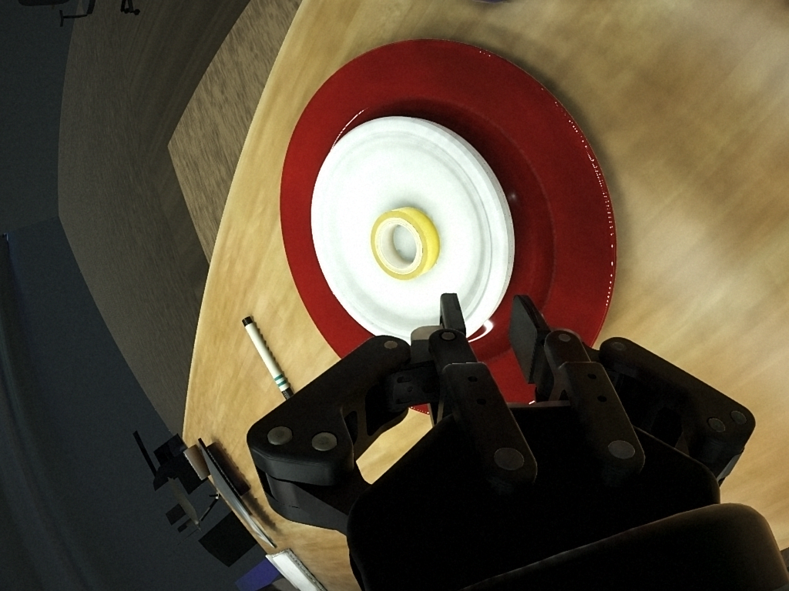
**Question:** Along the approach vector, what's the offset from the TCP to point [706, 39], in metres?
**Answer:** 0.014 m

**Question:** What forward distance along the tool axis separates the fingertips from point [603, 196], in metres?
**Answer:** 0.023 m

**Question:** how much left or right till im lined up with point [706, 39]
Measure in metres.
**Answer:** right by 0.114 m

